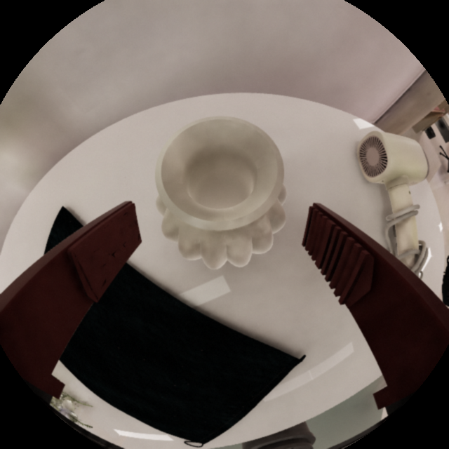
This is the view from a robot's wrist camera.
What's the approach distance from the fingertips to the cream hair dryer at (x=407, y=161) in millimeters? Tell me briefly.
67 millimetres in the pointing direction.
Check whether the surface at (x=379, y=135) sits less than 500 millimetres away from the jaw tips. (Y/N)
Y
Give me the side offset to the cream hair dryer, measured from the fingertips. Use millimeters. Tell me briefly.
217 millimetres right, roughly.
